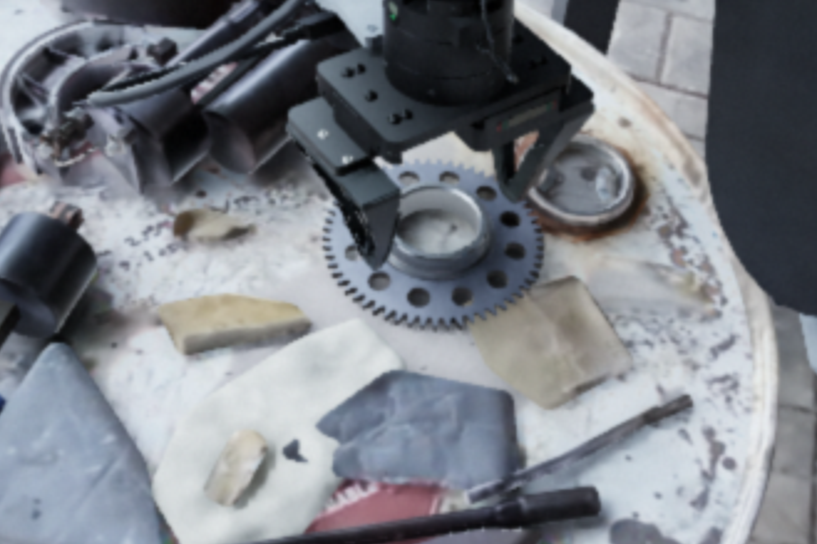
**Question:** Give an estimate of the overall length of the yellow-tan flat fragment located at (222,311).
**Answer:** The estimated length of the yellow-tan flat fragment located at (222,311) is 64 millimeters.

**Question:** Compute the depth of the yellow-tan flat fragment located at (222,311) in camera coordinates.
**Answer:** By my estimate, the yellow-tan flat fragment located at (222,311) is 600 millimeters from the camera.

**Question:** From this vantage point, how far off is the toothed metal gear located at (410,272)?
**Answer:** The toothed metal gear located at (410,272) has a depth from the camera of 624 millimeters.

